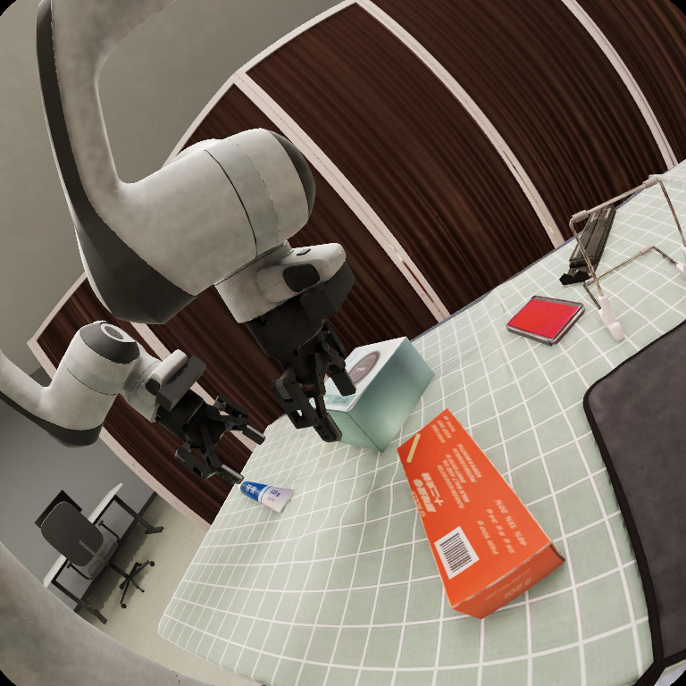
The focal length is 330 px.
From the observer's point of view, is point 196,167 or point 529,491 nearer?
point 196,167

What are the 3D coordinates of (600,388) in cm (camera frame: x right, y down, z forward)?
(27.5, 4.8, 27.1)

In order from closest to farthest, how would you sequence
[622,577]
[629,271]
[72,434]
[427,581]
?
[622,577]
[427,581]
[72,434]
[629,271]

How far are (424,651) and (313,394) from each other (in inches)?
10.97

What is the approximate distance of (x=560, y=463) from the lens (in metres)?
0.25

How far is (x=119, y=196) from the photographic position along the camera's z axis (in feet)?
0.48

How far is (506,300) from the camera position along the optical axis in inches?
22.66

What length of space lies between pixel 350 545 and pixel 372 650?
0.503 feet

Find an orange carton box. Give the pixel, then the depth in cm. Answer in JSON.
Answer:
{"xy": [489, 541], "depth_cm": 20.0}

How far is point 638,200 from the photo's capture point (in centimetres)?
44.2

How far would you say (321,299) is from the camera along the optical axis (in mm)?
275

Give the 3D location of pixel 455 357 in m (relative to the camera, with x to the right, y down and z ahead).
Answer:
(0.199, 0.026, 0.558)

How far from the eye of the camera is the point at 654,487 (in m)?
0.15

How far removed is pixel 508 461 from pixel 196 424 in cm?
42.4

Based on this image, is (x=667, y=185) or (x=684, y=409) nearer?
(x=684, y=409)

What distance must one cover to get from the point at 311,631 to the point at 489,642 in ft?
0.68

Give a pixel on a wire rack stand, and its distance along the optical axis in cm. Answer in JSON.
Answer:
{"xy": [607, 319], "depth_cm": 30.9}

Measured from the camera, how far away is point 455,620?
7.66 inches

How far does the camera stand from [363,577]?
0.30 metres
